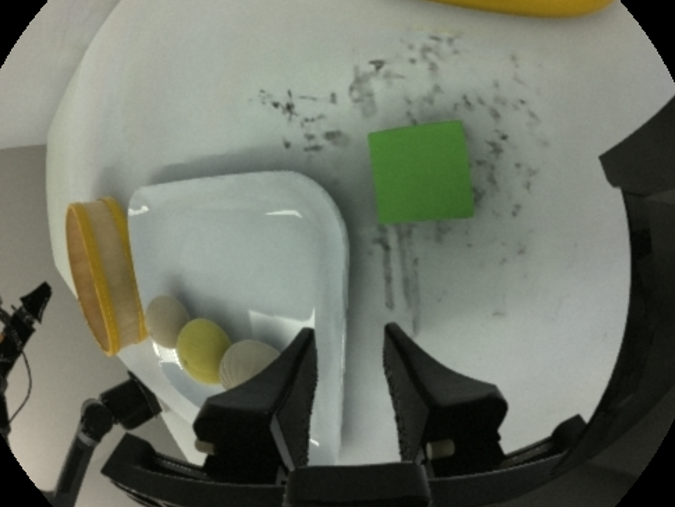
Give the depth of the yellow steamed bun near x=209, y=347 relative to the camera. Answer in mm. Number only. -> 158
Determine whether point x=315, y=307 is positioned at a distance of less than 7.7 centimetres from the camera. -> No
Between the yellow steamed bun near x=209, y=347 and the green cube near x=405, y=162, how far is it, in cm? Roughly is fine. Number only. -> 17
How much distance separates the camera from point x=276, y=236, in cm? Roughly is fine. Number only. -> 14
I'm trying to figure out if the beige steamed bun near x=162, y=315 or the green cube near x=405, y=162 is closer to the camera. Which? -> green cube
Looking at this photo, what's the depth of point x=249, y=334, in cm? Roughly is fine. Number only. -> 17
